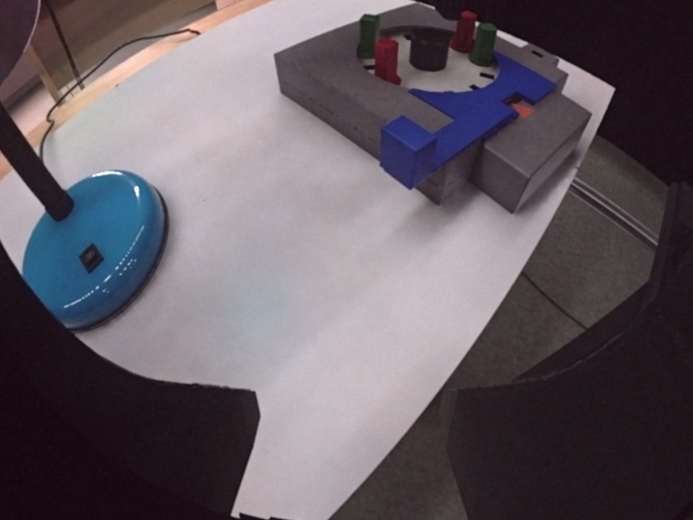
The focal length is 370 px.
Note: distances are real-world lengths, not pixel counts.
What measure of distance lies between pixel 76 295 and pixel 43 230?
8.7 centimetres

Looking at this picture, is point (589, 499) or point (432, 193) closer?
point (589, 499)

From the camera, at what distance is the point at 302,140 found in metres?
0.296

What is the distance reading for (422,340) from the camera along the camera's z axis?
0.680 feet

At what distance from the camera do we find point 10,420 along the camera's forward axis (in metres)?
0.012

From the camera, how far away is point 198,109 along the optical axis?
0.330m

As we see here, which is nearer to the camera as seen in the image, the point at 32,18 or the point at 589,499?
the point at 589,499

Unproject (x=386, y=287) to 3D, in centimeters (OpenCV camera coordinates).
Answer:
(2.4, 1.7, 22.5)

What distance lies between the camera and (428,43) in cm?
26.1

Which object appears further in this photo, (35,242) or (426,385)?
(35,242)

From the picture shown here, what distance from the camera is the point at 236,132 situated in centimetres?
30.6

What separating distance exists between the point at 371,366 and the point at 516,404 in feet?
0.480

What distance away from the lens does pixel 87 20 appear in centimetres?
102.3

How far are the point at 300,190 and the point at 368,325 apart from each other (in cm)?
11.4

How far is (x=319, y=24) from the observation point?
417mm

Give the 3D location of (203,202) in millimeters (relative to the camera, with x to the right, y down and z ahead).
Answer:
(-109, -44, 267)

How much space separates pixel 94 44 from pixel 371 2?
1382 millimetres
